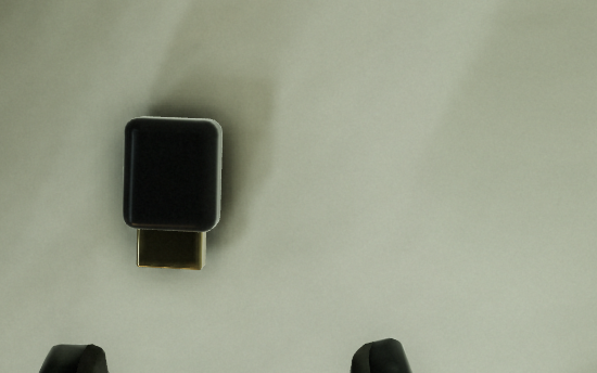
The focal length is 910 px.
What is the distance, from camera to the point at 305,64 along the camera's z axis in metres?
0.163

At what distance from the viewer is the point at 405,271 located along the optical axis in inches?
6.54

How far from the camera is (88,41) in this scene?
16.6 cm

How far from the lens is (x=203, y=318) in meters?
0.171

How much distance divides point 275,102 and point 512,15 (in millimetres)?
44

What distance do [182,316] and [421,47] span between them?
0.218ft

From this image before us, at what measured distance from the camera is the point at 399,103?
16.2 centimetres

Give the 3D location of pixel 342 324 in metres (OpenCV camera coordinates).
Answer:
(0.008, 0.025, 0.169)

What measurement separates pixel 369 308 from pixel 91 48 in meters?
0.070

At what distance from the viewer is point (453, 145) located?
0.162 m

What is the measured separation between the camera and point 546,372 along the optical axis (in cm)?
16.6

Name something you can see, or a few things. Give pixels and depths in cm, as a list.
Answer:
- small black adapter [180, 182]: 15.8 cm

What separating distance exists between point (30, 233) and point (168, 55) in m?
0.043

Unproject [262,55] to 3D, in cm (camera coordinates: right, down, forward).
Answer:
(-0.7, -2.4, 16.3)

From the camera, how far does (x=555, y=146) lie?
0.528 ft
